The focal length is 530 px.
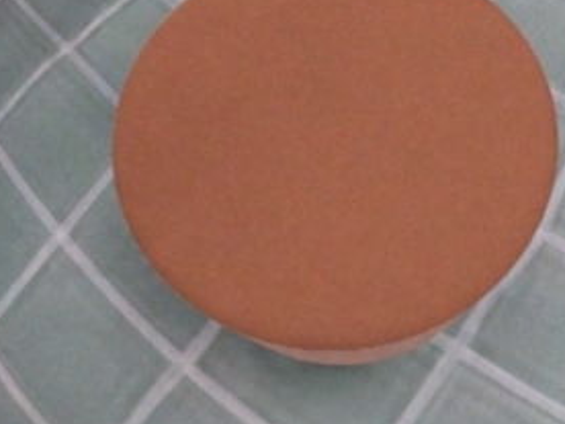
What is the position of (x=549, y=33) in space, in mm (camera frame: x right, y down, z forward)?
(79, -52, 135)

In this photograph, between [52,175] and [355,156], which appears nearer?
[355,156]

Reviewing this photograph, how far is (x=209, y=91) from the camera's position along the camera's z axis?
85 mm

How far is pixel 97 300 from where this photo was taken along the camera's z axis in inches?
5.01

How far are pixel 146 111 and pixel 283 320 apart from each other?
0.04 metres

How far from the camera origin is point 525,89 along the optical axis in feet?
0.25

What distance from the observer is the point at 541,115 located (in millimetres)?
75

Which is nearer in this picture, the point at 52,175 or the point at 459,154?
the point at 459,154

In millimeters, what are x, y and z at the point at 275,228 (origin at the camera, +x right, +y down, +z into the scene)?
(-1, 2, 76)

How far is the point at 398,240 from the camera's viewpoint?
0.238 feet

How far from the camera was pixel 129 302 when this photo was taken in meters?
0.13

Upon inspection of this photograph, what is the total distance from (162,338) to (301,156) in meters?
0.07

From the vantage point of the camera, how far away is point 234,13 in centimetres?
9.0

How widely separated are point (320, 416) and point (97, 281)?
0.06m

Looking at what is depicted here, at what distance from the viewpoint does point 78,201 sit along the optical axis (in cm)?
13.7

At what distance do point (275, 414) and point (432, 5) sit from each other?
0.300 feet

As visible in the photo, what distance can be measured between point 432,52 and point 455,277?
38mm

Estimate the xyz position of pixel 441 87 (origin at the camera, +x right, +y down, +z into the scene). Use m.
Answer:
(0.025, -0.020, 0.079)

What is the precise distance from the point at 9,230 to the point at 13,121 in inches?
1.37

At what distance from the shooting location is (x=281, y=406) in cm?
11.3
